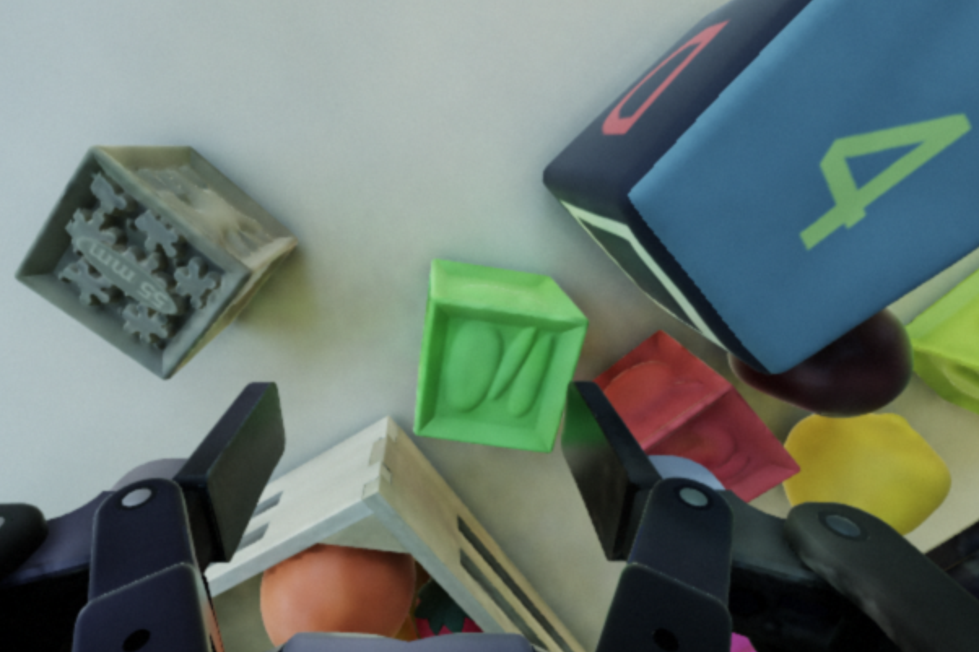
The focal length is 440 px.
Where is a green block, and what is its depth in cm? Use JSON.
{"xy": [490, 369], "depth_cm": 15.3}
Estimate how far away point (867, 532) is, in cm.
6.3
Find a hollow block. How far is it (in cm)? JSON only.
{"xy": [161, 213], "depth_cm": 13.2}
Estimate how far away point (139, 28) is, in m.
0.158
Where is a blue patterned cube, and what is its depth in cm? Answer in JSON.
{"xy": [810, 134], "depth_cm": 9.6}
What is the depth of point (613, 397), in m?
0.196
